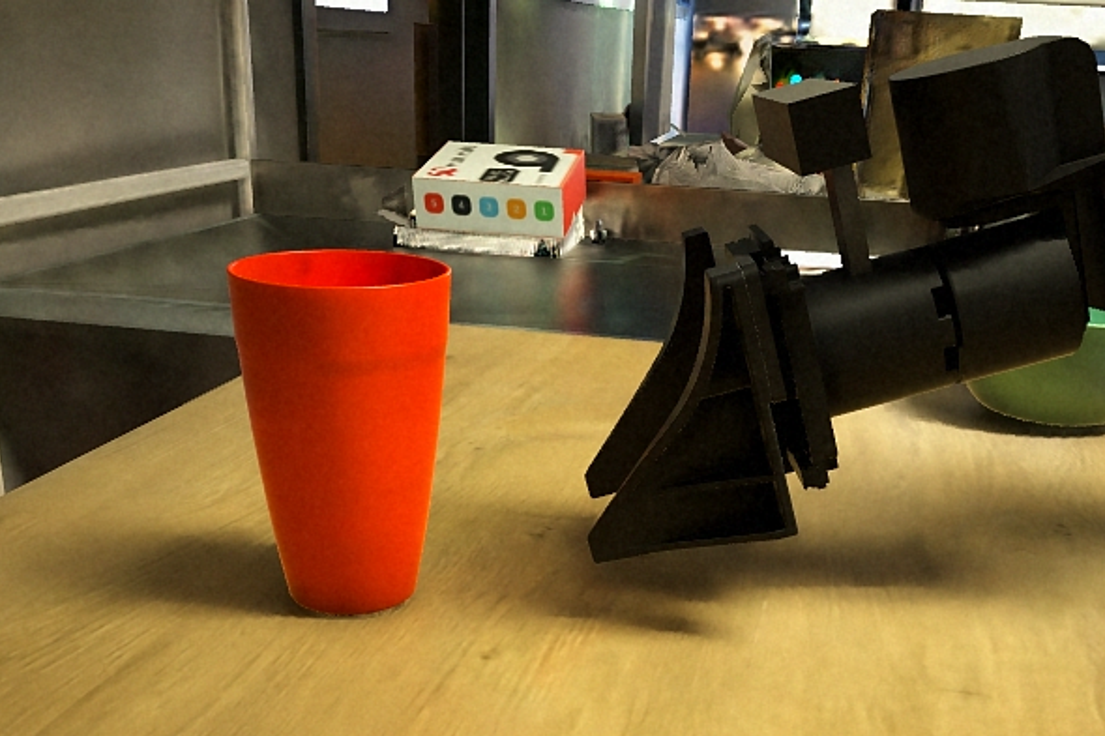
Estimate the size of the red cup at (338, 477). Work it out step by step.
True size: about 14.6 cm
Edges: (338, 249), (338, 613)
Apparent size = 613 - 249 = 364 px
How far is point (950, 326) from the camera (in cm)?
48.5
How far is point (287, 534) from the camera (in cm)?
49.2
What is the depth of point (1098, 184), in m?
0.48
